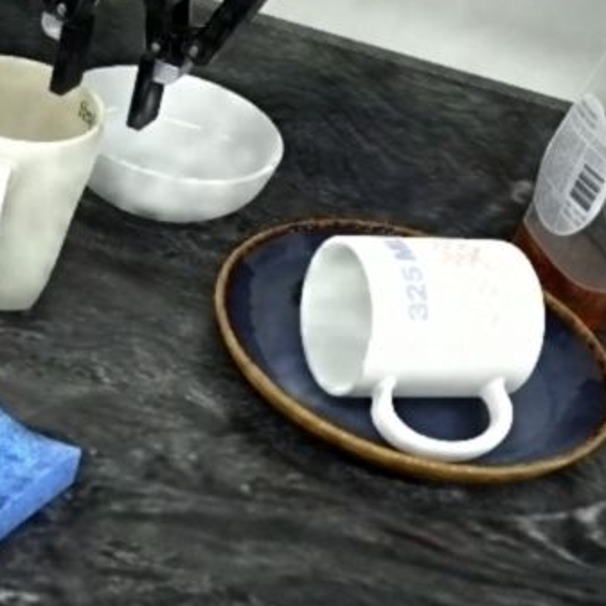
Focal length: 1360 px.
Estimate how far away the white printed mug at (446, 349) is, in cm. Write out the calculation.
Real span ≈ 11.8 cm
Opposite edges: (304, 345), (539, 352)
Span in the image = √((539 - 304)² + (352 - 345)²) = 235 px
Distance from the camera = focal length · real span / span in the image = 1360 · 11.8 / 235 = 68.3 cm
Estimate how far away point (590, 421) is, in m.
0.71
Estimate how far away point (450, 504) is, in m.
0.66
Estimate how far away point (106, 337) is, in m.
0.71
